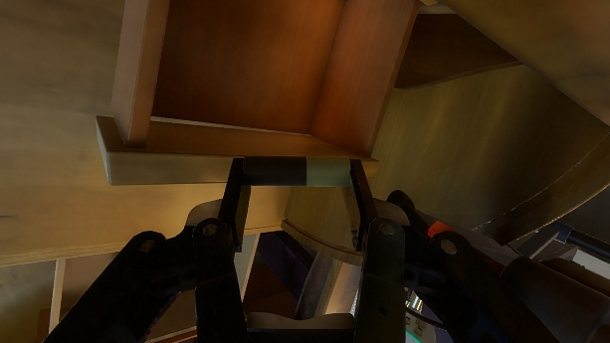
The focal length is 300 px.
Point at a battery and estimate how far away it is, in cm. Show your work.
Location: (336, 167)
Edges: (242, 170), (349, 171)
Size in pixels = √((349 - 242)² + (171 - 170)²) = 107 px
Real size ≈ 4.7 cm
Depth = focal length × real size / size in pixels = 300 × 4.7 / 107 = 13.2 cm
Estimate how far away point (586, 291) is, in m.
0.108
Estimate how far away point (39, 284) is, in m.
0.680
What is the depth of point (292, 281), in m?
0.758
